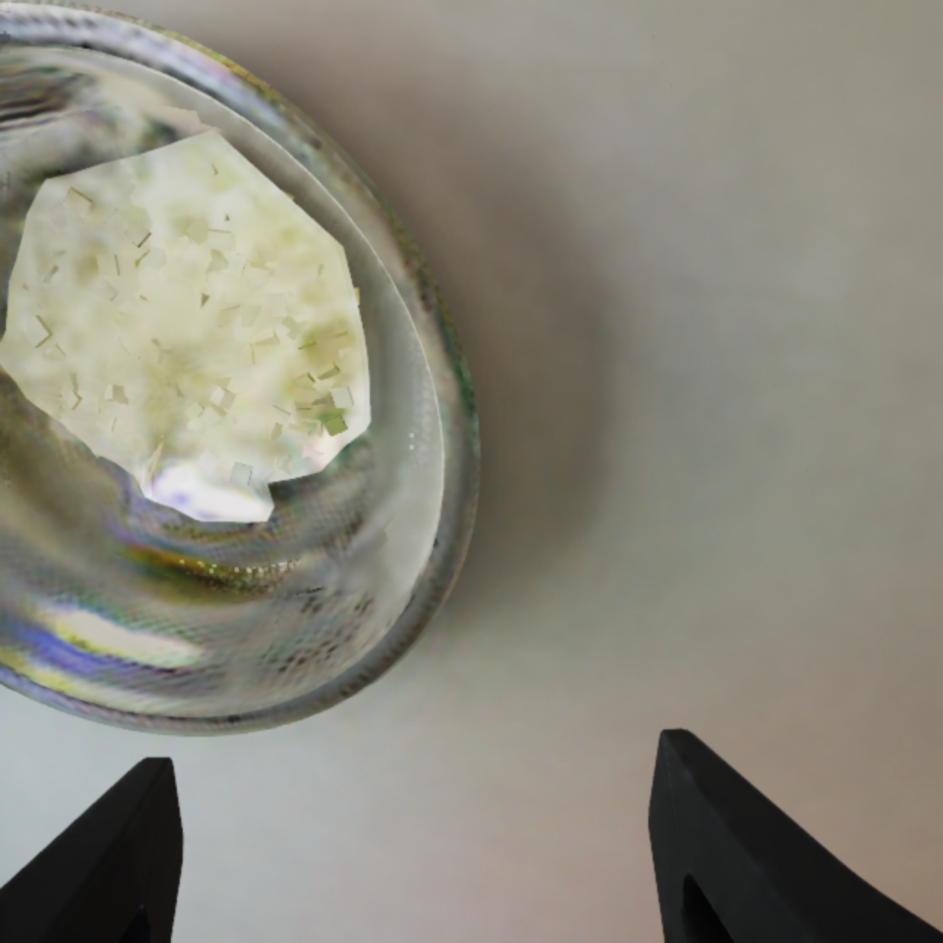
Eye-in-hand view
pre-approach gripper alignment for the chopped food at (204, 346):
4.1 cm to the left and 1.1 cm up.
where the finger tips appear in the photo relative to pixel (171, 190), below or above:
Below.
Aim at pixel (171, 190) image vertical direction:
Up.
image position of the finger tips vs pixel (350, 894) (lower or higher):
Higher.
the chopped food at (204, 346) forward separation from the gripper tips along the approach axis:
10.5 cm.
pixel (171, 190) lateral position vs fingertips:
4.4 cm to the left.
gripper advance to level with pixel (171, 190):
11.0 cm.
